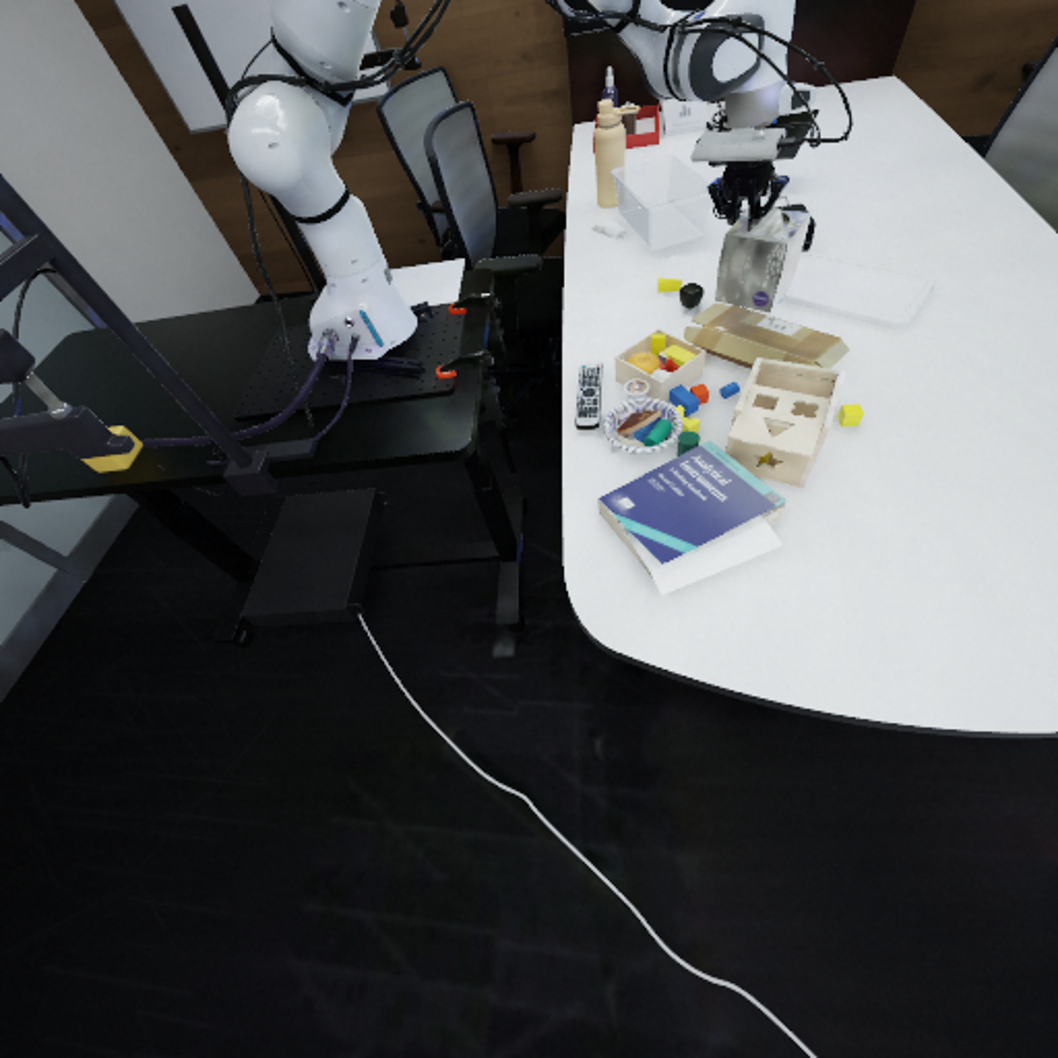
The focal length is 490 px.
the tissue box seen at column 780, row 240 physical width: 14.7 cm.
